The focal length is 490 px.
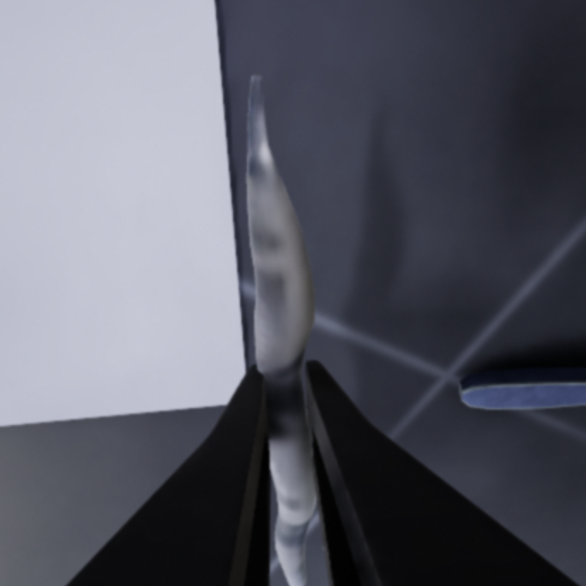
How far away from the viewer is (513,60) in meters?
0.125

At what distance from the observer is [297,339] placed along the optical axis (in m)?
0.096

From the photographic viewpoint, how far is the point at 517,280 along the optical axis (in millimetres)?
162

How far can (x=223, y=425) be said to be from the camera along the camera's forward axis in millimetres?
82

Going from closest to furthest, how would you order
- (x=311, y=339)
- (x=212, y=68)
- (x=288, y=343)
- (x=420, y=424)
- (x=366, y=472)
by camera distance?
(x=366, y=472), (x=288, y=343), (x=212, y=68), (x=311, y=339), (x=420, y=424)

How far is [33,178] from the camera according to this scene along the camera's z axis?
0.132m

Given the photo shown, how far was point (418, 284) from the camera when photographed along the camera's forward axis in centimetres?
16.0

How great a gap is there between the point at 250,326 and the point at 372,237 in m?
0.050

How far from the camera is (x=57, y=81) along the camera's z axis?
0.119 m

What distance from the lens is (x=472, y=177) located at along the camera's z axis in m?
0.142

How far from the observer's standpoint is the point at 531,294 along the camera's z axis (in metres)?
0.165

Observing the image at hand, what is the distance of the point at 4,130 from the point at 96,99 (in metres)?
0.026

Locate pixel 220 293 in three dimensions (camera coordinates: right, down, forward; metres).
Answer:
(-0.023, 0.000, 0.155)

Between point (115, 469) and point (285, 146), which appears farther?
point (115, 469)

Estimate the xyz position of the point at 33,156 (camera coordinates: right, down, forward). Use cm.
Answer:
(-6.9, -3.6, 12.8)

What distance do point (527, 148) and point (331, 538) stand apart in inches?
4.48

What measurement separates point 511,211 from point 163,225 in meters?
0.104

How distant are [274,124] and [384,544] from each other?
0.106 meters

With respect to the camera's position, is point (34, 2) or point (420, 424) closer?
point (34, 2)

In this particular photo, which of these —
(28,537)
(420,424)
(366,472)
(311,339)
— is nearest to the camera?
(366,472)

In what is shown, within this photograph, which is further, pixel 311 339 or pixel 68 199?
pixel 311 339

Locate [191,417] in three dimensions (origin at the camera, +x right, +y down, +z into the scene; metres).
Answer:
(-0.038, 0.047, 0.186)

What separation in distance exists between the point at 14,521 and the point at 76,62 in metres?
0.193
